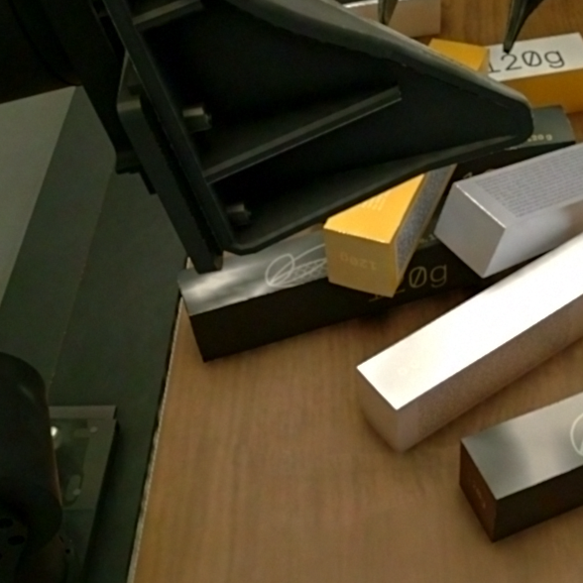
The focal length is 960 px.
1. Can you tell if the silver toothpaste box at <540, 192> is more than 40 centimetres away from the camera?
yes
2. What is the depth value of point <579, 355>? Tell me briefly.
55.3 centimetres.
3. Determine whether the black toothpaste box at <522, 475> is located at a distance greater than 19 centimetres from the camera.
yes
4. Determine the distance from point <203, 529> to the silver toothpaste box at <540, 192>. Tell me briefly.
Straight line: 26.5 centimetres.
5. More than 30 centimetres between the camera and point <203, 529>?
yes
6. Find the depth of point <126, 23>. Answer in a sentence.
The depth is 18.9 centimetres.
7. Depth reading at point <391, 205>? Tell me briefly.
Roughly 52.6 centimetres from the viewpoint.
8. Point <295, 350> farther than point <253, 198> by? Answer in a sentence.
Point <295, 350> is 34.1 centimetres farther back.
